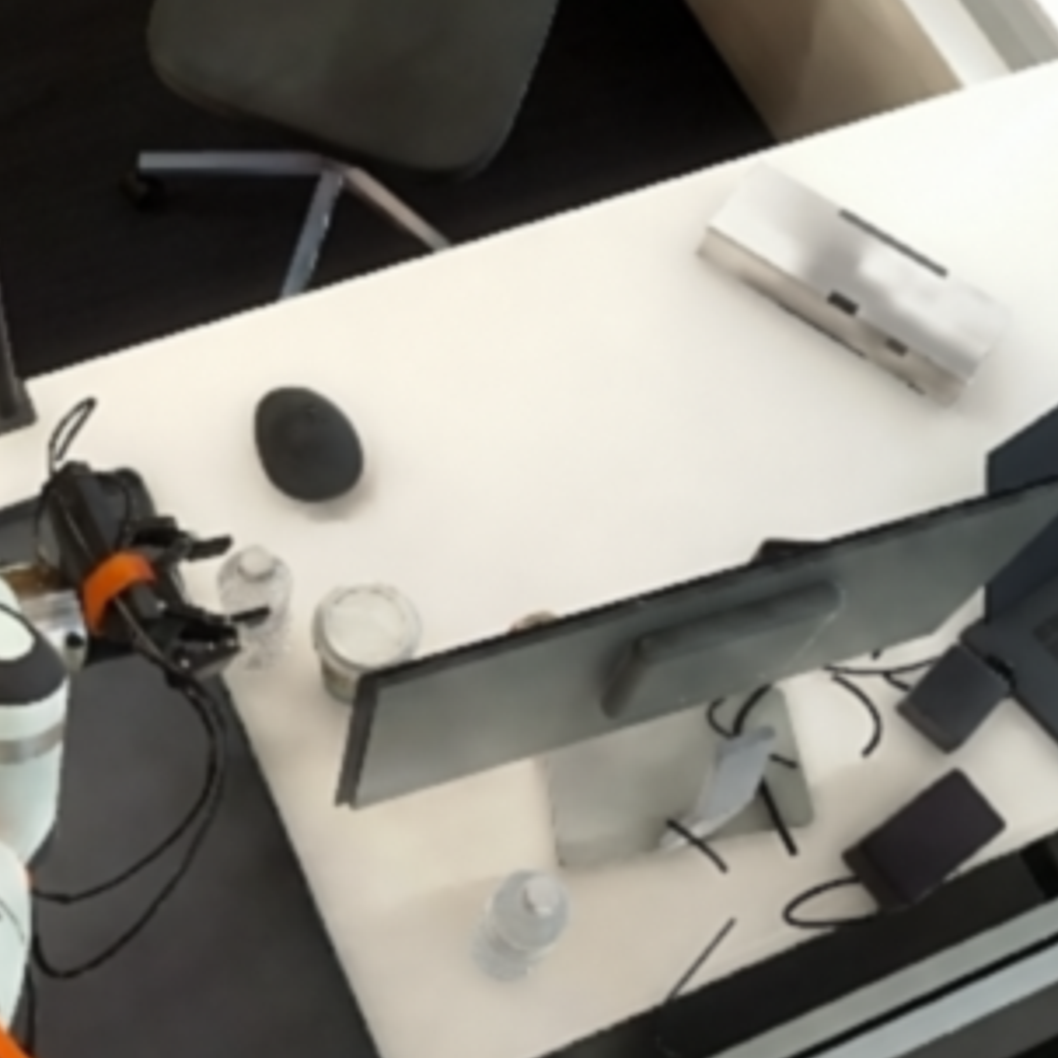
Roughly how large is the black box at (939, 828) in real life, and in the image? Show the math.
Actual span: about 12.7 cm
Opposite edges: (866, 887), (980, 796)
Apparent span = sqrt((980 - 866)^2 + (887 - 796)^2) = 146 px
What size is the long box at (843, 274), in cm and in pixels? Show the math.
Actual span: about 29.7 cm
Opposite edges: (726, 202), (981, 360)
Apparent span = sqrt((981 - 726)^2 + (360 - 202)^2) = 300 px
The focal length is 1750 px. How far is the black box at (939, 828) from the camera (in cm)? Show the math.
Depth = focal length * actual span / apparent span = 1750 * 12.7 / 146 = 152.2 cm
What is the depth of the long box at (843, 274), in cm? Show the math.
Depth = focal length * actual span / apparent span = 1750 * 29.7 / 300 = 173.2 cm
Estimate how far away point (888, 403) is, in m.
1.762
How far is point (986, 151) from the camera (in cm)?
191.3
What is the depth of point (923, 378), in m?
1.751
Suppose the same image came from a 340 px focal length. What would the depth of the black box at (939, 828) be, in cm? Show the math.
Depth = focal length * actual span / apparent span = 340 * 12.7 / 146 = 29.6 cm
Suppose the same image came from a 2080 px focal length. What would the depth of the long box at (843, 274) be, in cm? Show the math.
Depth = focal length * actual span / apparent span = 2080 * 29.7 / 300 = 205.9 cm
